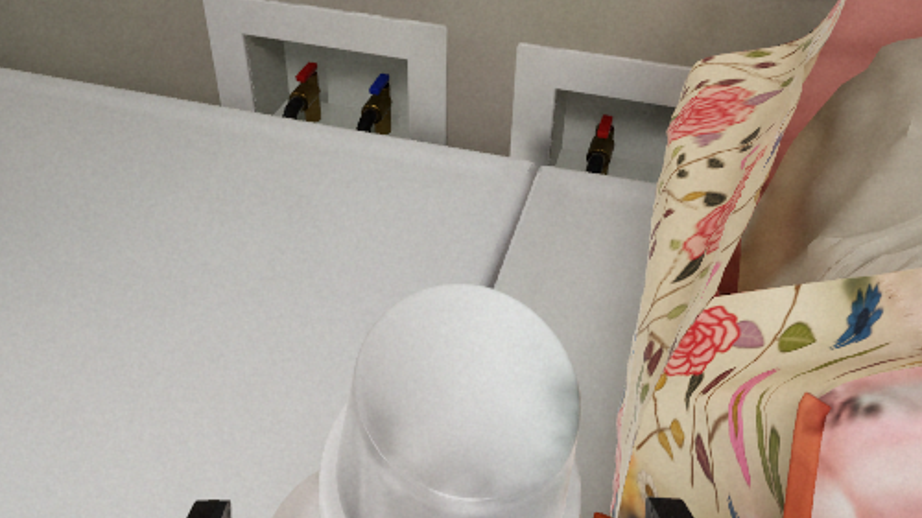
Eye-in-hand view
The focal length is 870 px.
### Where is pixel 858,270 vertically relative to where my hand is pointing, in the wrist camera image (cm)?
3.1 cm up.

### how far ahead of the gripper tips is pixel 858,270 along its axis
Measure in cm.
11.3 cm.

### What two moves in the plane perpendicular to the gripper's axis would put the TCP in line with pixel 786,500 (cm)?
You'd move 9.1 cm right and 1.5 cm down.

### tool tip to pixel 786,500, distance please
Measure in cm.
I estimate 9.9 cm.

